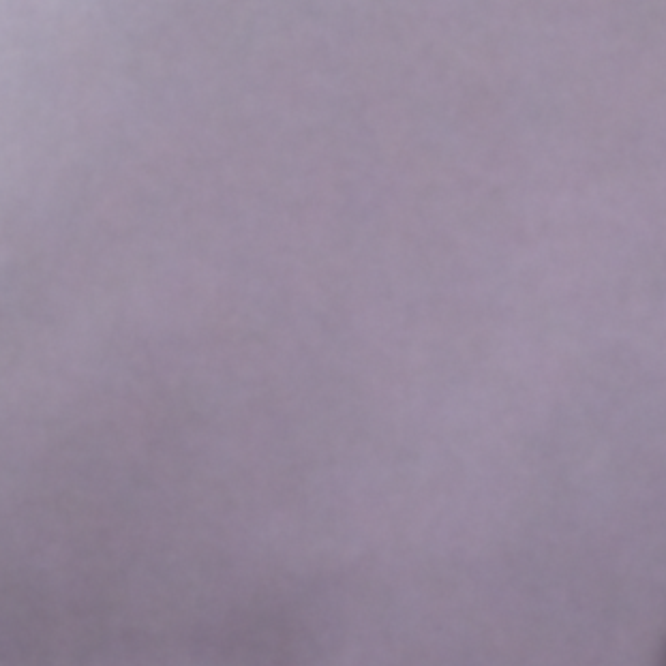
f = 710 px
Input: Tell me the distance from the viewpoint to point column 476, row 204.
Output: around 145 mm
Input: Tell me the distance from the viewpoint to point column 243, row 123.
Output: around 146 mm
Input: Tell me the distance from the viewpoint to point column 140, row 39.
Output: around 148 mm
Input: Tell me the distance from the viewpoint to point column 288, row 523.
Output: around 142 mm
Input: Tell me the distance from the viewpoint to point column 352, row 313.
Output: around 144 mm
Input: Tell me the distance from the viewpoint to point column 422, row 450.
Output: around 142 mm
